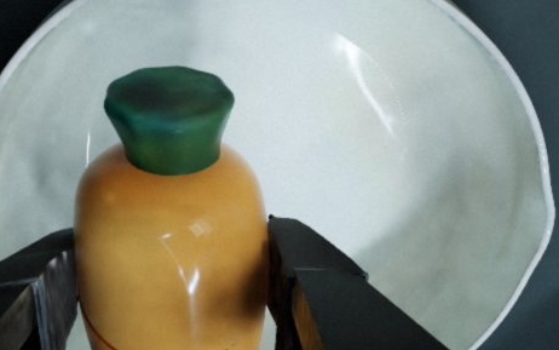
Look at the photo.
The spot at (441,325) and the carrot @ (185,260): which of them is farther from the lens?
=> The spot at (441,325) is deeper.
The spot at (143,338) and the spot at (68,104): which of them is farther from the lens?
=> The spot at (68,104) is deeper.
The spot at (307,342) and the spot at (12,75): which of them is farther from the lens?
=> The spot at (12,75) is deeper.
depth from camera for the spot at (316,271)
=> That's 0.132 metres.
